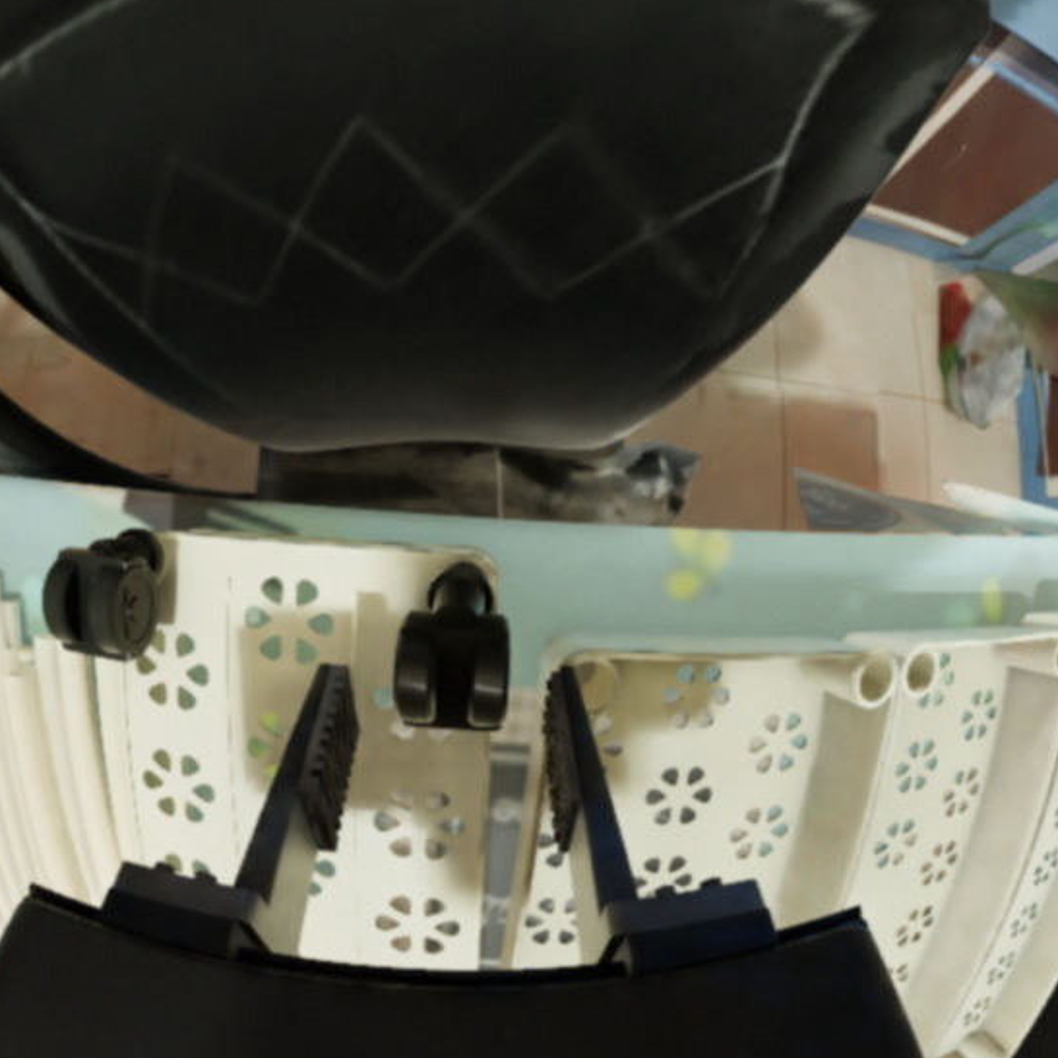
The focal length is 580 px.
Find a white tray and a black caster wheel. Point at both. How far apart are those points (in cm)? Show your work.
White tray: at (1045, 677), depth ~ 17.7 cm
Black caster wheel: at (431, 681), depth ~ 13.4 cm
Gap in the image plane ~ 29.9 cm
Depth gap = 17.7 - 13.4 = 4.3 cm
Distance = sqrt(gap in the image plane**2 + depth gap**2) = sqrt(29.9**2 + 4.3**2) = 30.2 cm
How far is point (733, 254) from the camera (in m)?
0.213
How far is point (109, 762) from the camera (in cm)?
19.6
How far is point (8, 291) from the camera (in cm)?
20.9
